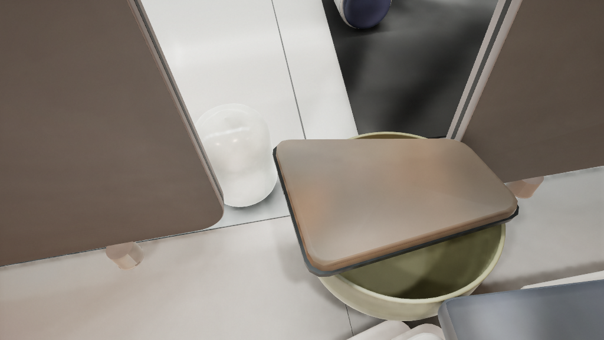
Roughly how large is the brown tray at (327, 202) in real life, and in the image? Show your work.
Real size ~ 14.3 cm
Edges: (289, 213), (478, 156)
Apparent size = sqrt((478 - 289)**2 + (213 - 156)**2) = 197 px
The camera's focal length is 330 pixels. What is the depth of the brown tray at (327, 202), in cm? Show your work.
Depth = focal length * real size / apparent size = 330 * 14.3 / 197 = 24.0 cm
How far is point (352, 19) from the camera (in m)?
0.536
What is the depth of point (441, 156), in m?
0.243
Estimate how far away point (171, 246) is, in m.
0.331
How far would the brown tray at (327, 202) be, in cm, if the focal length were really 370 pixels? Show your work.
Depth = focal length * real size / apparent size = 370 * 14.3 / 197 = 26.9 cm
